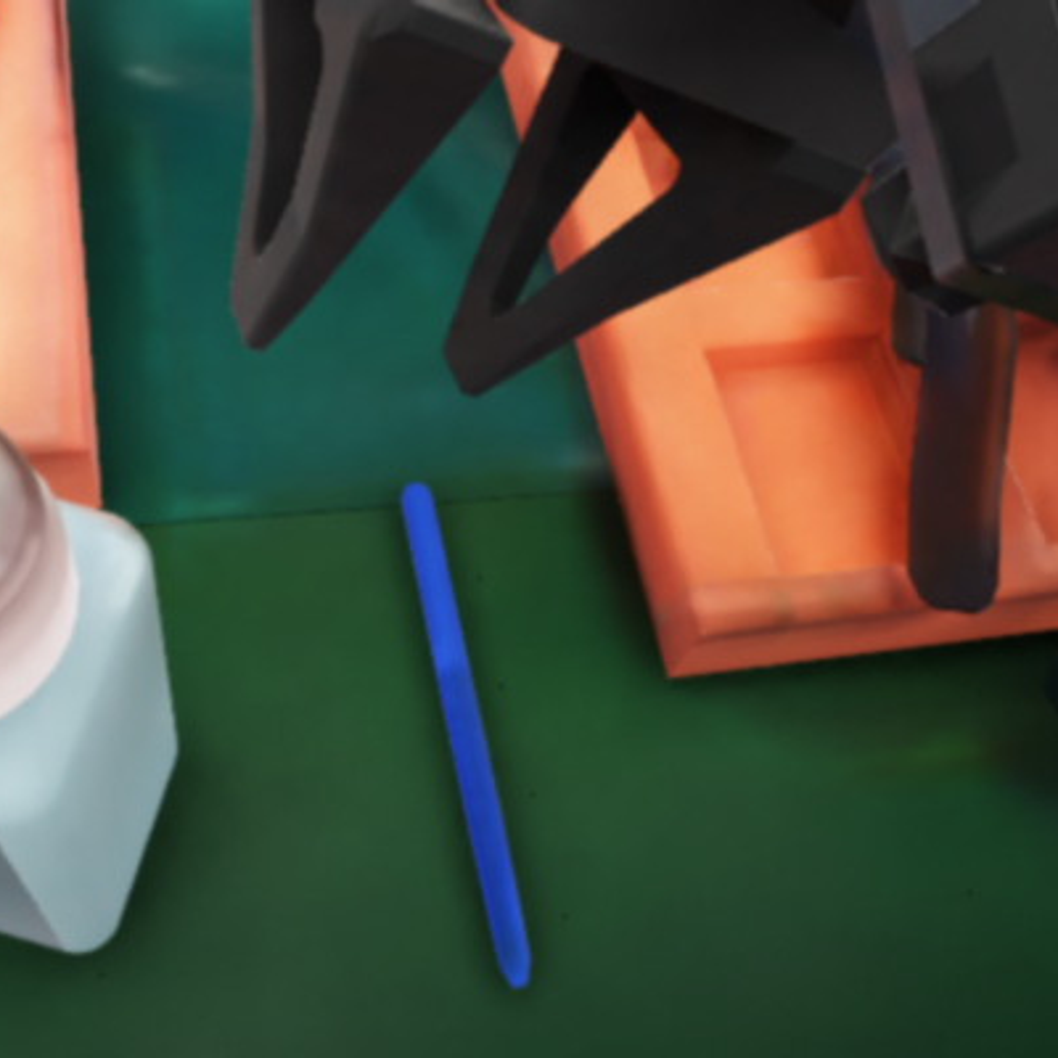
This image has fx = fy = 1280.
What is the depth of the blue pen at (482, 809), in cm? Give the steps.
Actual size ≈ 12.1 cm
Endpoints: (415, 484), (519, 986)
Size in pixels = √((519 − 415)² + (986 − 484)²) = 513 px
Distance = focal length × actual size ÷ size in pixels = 1280 × 12.1 ÷ 513 = 30.2 cm
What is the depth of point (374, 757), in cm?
29.6
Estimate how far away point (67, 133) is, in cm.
34.4
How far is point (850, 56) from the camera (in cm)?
18.1
